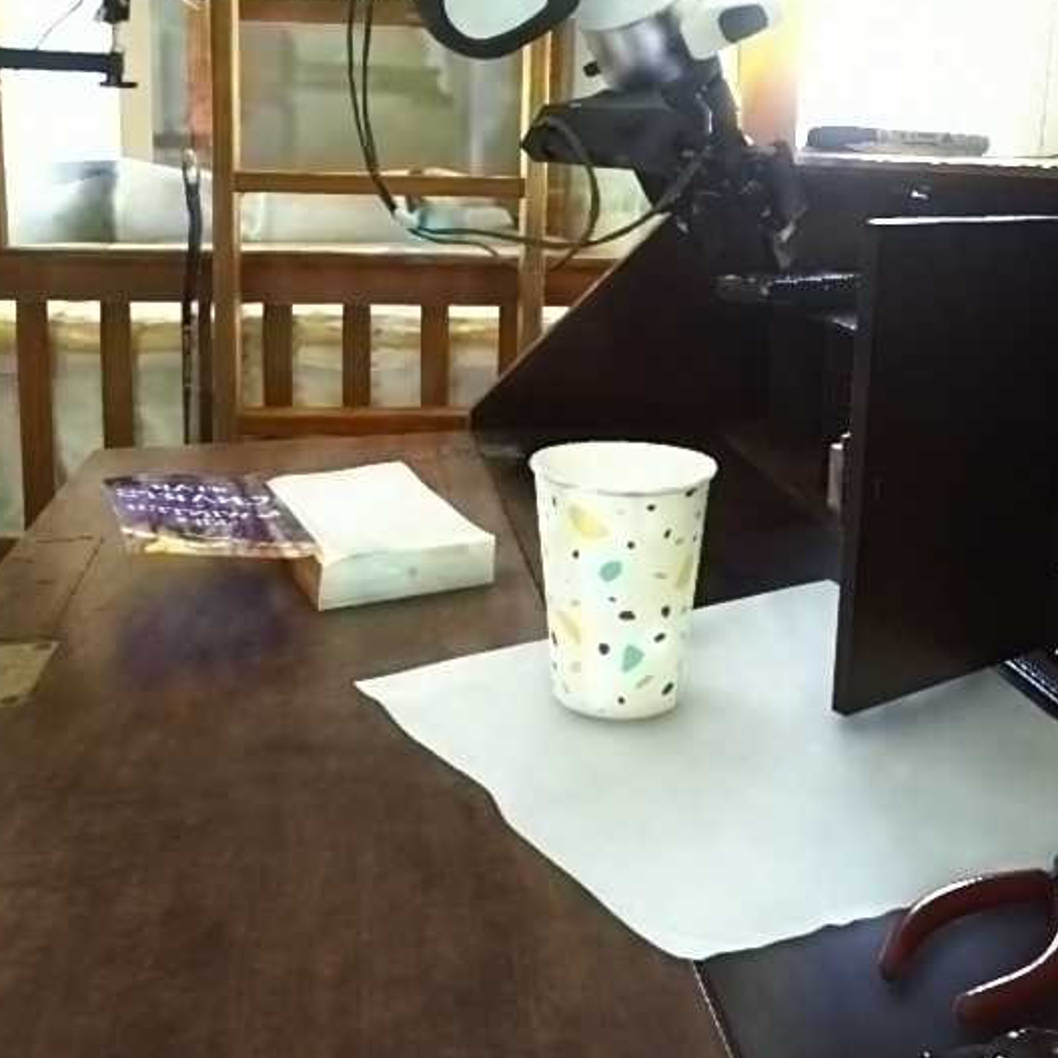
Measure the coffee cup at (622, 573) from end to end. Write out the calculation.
Real size ≈ 13.4 cm
Endpoints: (622, 442), (622, 718)
Size in pixels = 718 - 442 = 276 px
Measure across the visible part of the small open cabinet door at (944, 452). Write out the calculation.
Real size ≈ 22.3 cm
Endpoints: (922, 691), (967, 218)
Size in pixels = √((967 - 922)² + (691 - 218)²) = 475 px
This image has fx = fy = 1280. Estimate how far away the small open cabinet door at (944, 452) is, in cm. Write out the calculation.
Distance = focal length · real size / size in pixels = 1280 · 22.3 / 475 = 60.1 cm
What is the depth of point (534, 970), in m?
0.410
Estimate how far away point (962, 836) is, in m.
0.490
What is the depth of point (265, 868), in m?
0.470
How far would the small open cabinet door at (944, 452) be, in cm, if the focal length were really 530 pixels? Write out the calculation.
Distance = focal length · real size / size in pixels = 530 · 22.3 / 475 = 24.9 cm
